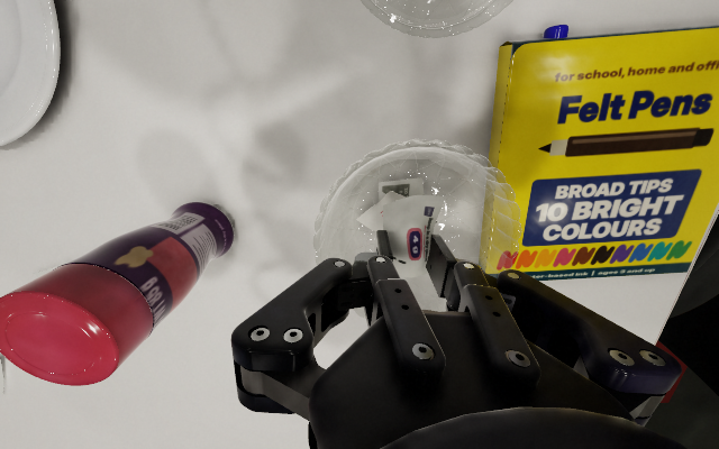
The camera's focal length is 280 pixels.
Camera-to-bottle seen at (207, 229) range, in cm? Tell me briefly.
About 19.3cm from the camera.
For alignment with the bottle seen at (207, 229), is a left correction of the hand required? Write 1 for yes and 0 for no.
1
